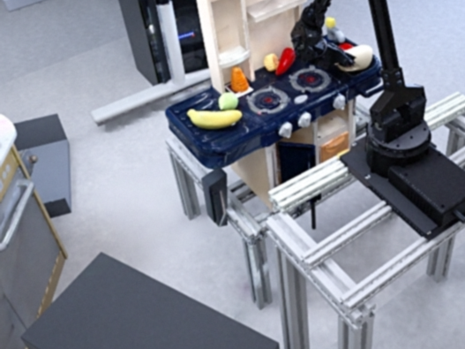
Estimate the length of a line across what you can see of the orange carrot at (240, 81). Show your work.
True size: about 5.2 cm
Opposite edges: (240, 68), (240, 92)
Size in the image = 92 - 68 = 24 px
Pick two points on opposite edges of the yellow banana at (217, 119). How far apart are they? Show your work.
True size: about 9.3 cm
Opposite edges: (190, 119), (238, 120)
Size in the image = sqrt((238 - 190)^2 + (120 - 119)^2) = 48 px
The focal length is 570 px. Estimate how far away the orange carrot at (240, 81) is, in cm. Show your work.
Distance from the camera = focal length * true size / size in the image = 570 * 5.2 / 24 = 123.5 cm
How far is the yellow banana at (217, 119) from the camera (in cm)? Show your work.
Distance from the camera = focal length * true size / size in the image = 570 * 9.3 / 48 = 110.4 cm
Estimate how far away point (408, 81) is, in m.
2.050
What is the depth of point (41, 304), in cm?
137.1
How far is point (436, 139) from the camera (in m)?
1.806
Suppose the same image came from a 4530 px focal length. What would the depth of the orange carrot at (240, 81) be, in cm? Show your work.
Distance from the camera = focal length * true size / size in the image = 4530 * 5.2 / 24 = 981.5 cm
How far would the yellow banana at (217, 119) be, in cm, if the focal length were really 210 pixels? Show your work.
Distance from the camera = focal length * true size / size in the image = 210 * 9.3 / 48 = 40.7 cm
